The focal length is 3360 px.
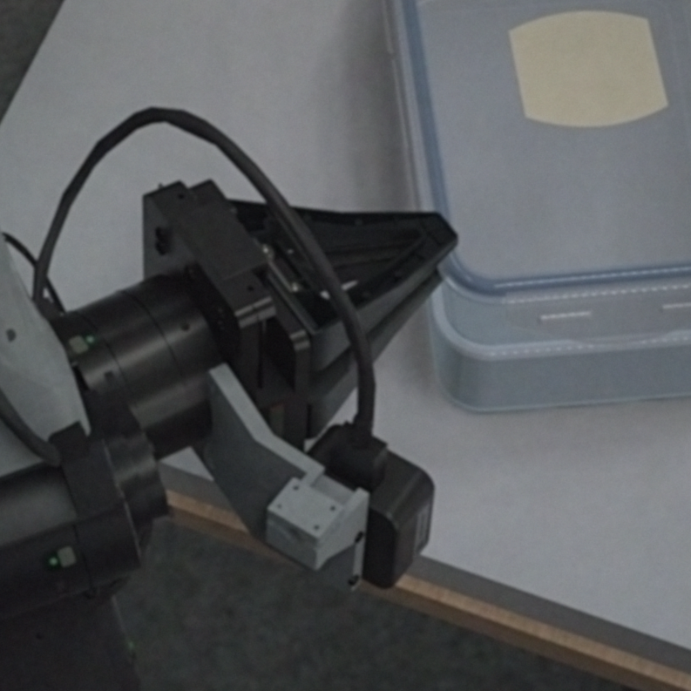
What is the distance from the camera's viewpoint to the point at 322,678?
1.859 metres

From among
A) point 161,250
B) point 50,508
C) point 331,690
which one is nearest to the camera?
point 50,508

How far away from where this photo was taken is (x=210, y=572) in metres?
1.888

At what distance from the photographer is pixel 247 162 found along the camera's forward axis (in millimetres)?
1004

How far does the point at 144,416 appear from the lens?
1082 millimetres

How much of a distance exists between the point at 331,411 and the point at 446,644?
755 mm

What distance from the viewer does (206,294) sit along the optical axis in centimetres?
108.1

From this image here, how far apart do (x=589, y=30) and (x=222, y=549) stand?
0.746 m

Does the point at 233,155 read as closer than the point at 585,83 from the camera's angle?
Yes

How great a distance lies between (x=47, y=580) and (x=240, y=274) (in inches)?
5.10

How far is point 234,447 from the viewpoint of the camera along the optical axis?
42.77 inches

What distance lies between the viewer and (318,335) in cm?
108.9

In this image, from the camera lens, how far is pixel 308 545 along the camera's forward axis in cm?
104.3

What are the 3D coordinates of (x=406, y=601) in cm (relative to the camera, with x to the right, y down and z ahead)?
(2.2, 9.4, 123.0)

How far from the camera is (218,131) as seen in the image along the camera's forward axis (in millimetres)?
1009

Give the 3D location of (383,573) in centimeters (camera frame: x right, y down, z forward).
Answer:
(1.2, 7.4, 108.8)

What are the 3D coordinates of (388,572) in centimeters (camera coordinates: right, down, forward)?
(1.4, 7.4, 108.6)

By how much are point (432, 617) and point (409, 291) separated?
763mm

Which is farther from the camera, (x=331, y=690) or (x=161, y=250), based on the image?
(x=331, y=690)

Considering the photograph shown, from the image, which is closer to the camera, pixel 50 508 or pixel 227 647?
pixel 50 508

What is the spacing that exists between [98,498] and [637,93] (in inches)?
11.50

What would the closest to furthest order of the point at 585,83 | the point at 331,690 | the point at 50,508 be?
the point at 50,508 → the point at 585,83 → the point at 331,690

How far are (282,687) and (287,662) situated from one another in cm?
1.5
